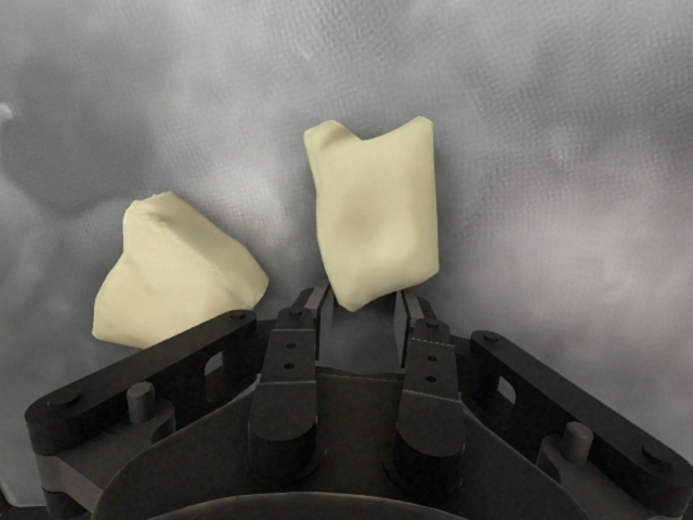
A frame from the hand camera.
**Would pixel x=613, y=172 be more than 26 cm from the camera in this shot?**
no

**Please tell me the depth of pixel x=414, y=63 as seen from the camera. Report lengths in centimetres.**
Looks like 13.4 cm.

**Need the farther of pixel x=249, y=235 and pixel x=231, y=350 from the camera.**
Pixel x=249, y=235 is further.

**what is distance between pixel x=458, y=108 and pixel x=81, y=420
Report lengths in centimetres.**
Around 15.7 cm, point to point.

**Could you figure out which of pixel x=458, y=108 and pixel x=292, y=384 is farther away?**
Pixel x=458, y=108 is more distant.

